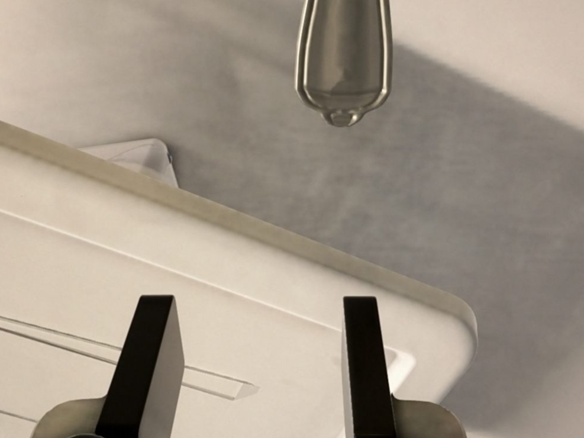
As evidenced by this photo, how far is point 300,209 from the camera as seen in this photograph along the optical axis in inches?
14.61

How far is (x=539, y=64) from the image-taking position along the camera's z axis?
1.064 feet

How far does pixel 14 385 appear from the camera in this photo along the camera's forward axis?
0.898 feet

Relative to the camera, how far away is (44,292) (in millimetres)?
249

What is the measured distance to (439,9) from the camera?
1.019 feet

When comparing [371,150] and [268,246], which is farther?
[371,150]

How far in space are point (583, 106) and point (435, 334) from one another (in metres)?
0.16

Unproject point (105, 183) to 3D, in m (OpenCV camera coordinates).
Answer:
(-0.061, -0.011, 0.221)

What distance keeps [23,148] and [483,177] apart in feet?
0.77

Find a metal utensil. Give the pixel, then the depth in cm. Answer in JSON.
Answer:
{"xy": [334, 80], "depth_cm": 17.4}

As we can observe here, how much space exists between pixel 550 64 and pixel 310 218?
0.479ft

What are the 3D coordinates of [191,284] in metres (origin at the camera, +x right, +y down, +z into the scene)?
(-0.037, 0.024, 0.247)

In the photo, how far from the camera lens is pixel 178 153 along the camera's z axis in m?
0.35

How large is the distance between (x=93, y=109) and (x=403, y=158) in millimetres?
160

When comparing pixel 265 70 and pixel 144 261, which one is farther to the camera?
pixel 265 70

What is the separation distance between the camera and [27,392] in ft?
0.91

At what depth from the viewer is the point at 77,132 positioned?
347 mm

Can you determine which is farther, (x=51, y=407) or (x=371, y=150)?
(x=371, y=150)
